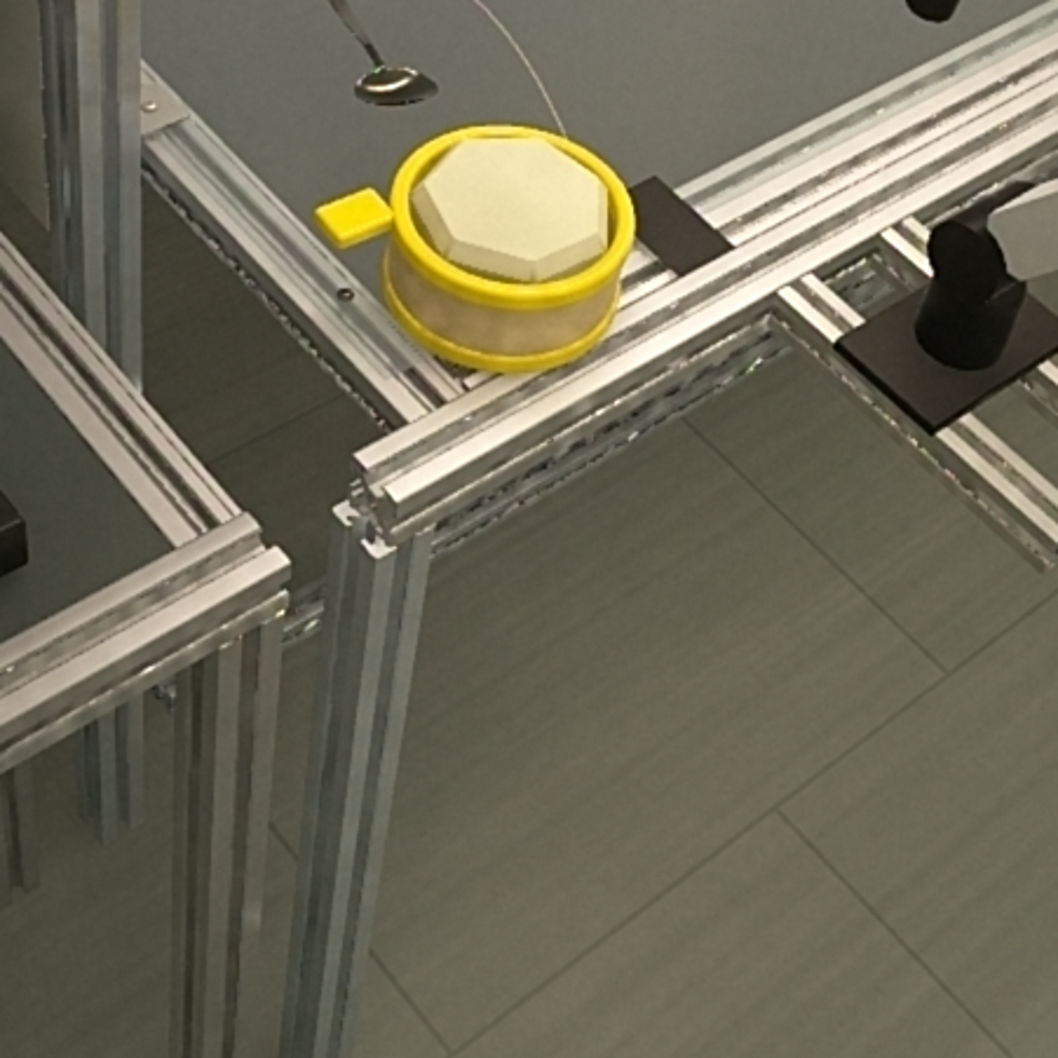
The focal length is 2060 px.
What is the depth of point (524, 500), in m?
1.857
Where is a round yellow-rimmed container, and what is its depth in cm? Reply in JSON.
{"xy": [507, 299], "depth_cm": 107.6}
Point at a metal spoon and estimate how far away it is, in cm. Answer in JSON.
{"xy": [392, 92], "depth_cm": 126.3}
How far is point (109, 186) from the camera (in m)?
1.208
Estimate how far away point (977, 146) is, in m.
1.346
